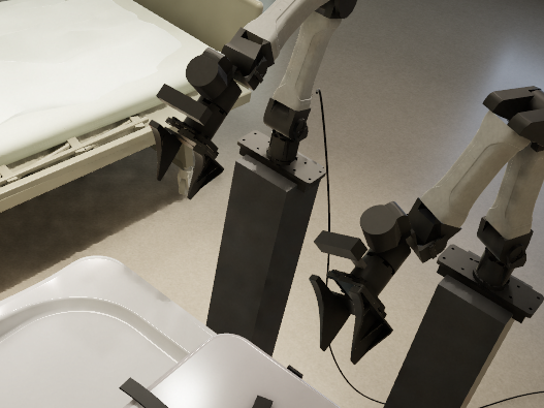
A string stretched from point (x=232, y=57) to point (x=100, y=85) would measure 4.3 feet.
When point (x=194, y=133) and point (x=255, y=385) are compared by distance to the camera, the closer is point (x=255, y=385).
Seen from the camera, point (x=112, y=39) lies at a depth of 8.8 feet.
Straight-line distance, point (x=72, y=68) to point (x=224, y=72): 4.5 feet.
